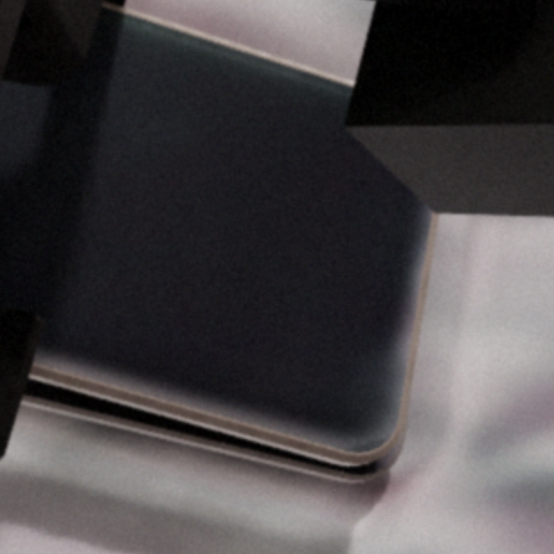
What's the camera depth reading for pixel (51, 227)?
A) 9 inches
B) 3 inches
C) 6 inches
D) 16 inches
A)
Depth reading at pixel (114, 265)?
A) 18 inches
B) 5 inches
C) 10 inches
C)
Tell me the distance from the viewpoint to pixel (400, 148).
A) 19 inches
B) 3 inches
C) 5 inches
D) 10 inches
C)
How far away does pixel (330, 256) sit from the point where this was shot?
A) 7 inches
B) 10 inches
B)
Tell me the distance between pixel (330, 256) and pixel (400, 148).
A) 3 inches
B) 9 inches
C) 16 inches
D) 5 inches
D)
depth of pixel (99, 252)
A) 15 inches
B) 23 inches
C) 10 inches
C)
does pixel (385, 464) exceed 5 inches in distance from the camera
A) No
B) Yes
B)
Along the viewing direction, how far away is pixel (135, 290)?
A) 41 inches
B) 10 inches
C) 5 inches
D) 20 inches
B)
